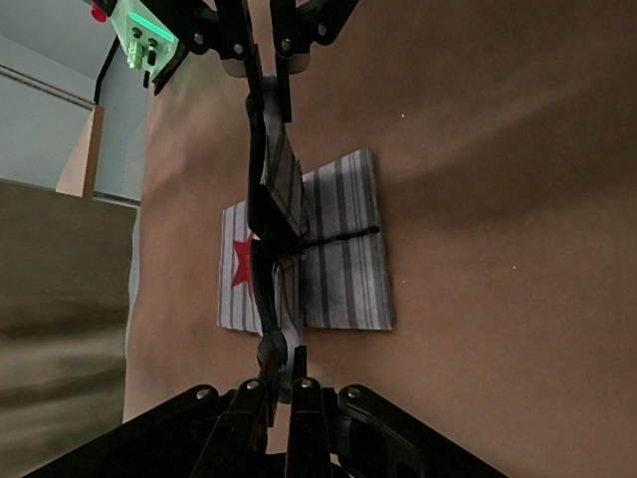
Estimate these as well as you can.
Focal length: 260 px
Guess how far the surface at (x=596, y=466) is from the lens. (Unit: centimetres) A rough figure will do.
=> 14 cm
the surface at (x=518, y=256) or the surface at (x=210, y=352) nearer to camera
=> the surface at (x=518, y=256)
Find the distance between the surface at (x=612, y=295) and the camera. (Unit: centimetres) A rough figure will do.
=> 14 cm
